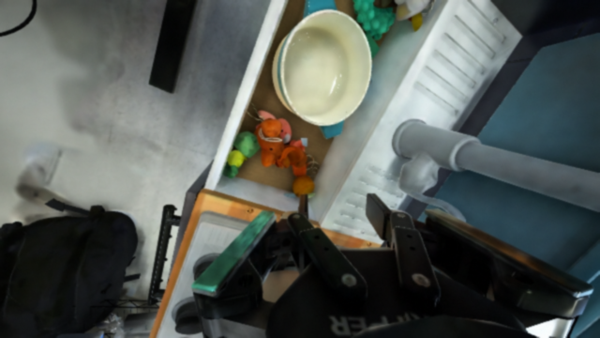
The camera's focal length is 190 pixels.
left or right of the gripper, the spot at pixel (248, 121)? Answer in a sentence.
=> With respect to the fingers, the spot at pixel (248, 121) is located on the left.
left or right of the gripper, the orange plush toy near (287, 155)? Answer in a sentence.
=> With respect to the fingers, the orange plush toy near (287, 155) is located on the left.
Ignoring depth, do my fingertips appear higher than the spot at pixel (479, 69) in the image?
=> No.
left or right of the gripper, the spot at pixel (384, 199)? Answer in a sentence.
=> With respect to the fingers, the spot at pixel (384, 199) is located on the right.
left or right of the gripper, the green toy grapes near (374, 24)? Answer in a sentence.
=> With respect to the fingers, the green toy grapes near (374, 24) is located on the right.
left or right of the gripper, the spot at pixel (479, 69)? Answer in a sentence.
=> With respect to the fingers, the spot at pixel (479, 69) is located on the right.
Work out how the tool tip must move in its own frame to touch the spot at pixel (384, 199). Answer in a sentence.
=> In the gripper's frame, the offset from the fingertips to the spot at pixel (384, 199) is 9.1 cm right, 4.4 cm down and 9.9 cm forward.
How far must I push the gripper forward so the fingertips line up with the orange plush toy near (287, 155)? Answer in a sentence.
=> The axial distance from the jaws to the orange plush toy near (287, 155) is 8.9 cm.
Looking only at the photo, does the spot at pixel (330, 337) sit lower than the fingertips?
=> Yes.
